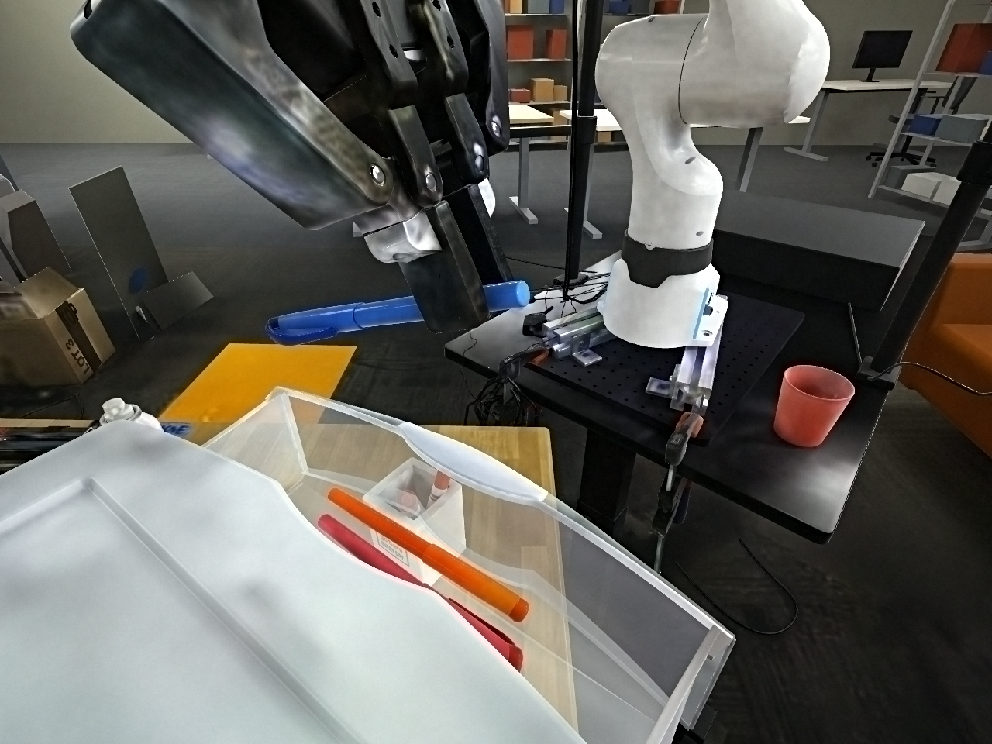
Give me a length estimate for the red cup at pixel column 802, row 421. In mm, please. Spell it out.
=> One hundred three millimetres
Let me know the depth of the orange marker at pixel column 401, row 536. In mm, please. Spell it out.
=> Two hundred sixty-three millimetres
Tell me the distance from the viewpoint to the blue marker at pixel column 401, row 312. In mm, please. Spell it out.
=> One hundred eighty millimetres
